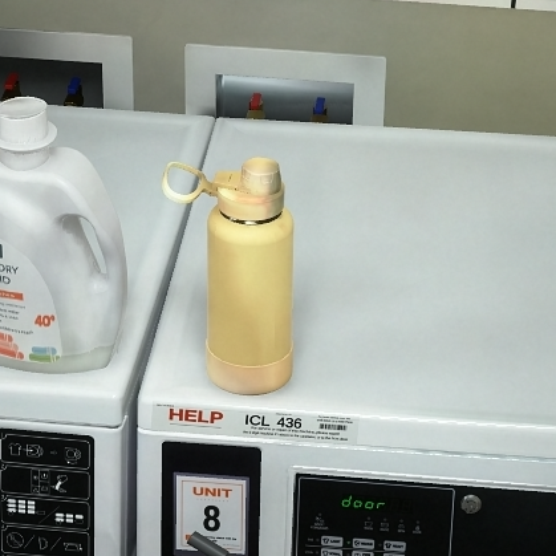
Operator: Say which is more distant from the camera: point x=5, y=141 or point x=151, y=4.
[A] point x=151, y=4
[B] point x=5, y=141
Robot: A
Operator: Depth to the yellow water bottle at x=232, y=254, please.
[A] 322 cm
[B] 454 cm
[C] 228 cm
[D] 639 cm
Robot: C
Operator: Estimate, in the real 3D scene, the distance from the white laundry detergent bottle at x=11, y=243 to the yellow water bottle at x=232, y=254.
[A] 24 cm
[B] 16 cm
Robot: A
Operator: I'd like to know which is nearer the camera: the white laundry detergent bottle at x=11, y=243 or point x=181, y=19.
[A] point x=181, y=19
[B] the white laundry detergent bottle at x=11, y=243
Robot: B
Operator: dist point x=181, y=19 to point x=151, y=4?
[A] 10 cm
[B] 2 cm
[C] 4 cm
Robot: C
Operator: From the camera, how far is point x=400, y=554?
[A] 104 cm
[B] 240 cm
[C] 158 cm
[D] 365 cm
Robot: B
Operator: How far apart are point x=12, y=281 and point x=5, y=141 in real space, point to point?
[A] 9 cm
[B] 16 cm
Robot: B
